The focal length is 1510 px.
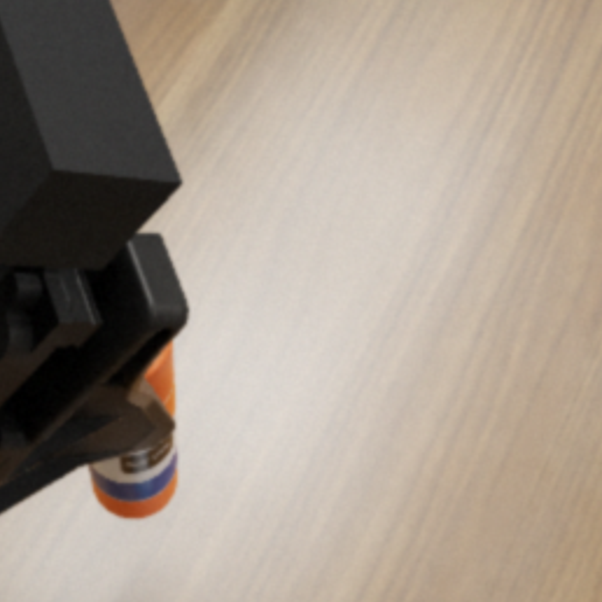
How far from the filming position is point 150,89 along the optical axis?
634mm

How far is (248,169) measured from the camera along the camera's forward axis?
62.1cm

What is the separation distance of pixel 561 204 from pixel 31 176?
425 mm

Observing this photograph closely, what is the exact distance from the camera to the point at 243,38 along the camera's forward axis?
0.65m

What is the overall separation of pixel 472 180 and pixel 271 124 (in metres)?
0.09

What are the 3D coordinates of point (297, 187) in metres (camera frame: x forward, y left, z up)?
(0.619, 0.002, 0.046)

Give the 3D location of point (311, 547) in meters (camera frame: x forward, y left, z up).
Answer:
(0.552, -0.004, -0.090)

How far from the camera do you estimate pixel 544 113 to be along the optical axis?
0.65 metres

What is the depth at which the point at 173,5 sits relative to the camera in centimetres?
65.4

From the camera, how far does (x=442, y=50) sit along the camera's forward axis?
65.5cm

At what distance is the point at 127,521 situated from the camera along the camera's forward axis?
1.806 feet

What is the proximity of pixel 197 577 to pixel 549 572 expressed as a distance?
0.422ft

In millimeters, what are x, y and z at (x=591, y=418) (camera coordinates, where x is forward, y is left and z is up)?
(585, -110, -45)

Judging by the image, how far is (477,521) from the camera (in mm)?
562

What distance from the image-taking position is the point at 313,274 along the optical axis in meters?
0.60

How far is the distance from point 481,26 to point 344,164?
0.09m
